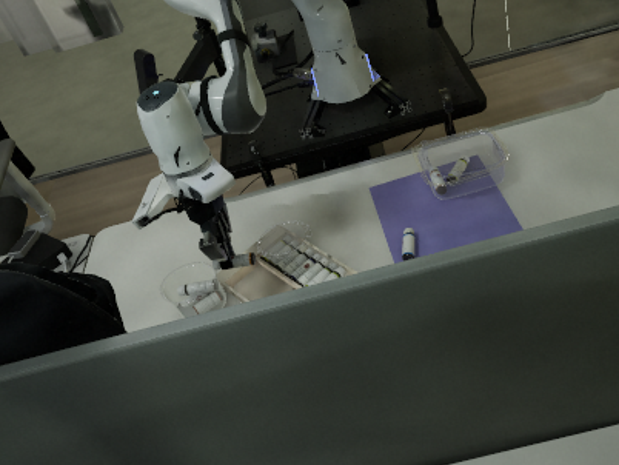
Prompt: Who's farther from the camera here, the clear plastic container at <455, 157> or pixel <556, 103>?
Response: Pixel <556, 103>, by depth.

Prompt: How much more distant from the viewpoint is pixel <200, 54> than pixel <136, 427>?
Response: About 90 cm further away.

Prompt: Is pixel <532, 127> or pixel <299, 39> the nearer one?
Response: Pixel <532, 127> is nearer.

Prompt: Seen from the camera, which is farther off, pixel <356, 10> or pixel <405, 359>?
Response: Pixel <356, 10> is deeper.

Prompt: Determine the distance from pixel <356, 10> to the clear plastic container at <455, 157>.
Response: Just about 98 cm.

